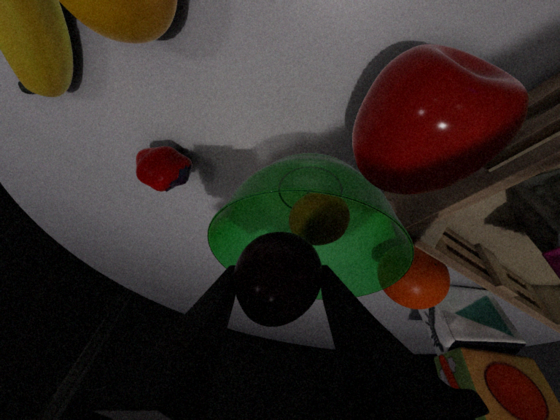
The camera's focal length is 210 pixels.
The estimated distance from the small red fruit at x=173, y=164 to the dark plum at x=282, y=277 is 146 mm.
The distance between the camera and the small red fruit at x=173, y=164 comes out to 186 mm.
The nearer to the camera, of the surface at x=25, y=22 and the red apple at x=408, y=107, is the red apple at x=408, y=107.
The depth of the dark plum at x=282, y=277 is 102 mm.
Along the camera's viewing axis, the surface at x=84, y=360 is 690 mm out.
